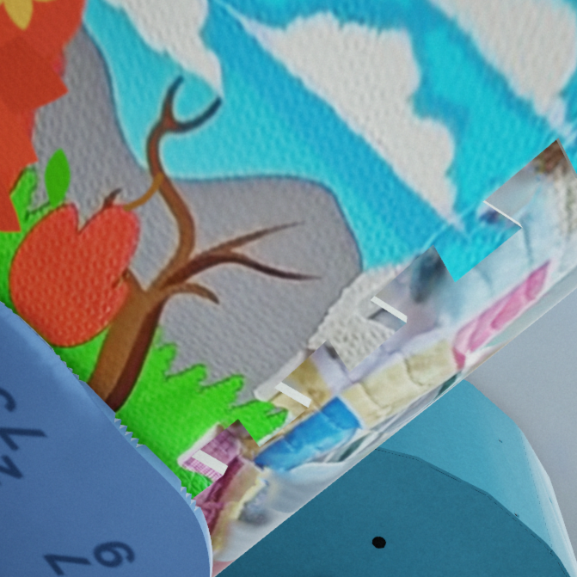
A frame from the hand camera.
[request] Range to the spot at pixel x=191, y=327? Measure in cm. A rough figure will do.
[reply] 32 cm
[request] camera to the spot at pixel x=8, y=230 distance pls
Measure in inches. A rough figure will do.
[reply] 13 in
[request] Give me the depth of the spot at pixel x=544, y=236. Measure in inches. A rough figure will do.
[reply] 12 in
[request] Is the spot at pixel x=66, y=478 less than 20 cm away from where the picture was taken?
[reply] no
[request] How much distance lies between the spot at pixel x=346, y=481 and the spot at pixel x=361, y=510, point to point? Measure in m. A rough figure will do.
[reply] 0.03 m
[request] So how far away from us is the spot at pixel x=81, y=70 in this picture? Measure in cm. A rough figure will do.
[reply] 29 cm
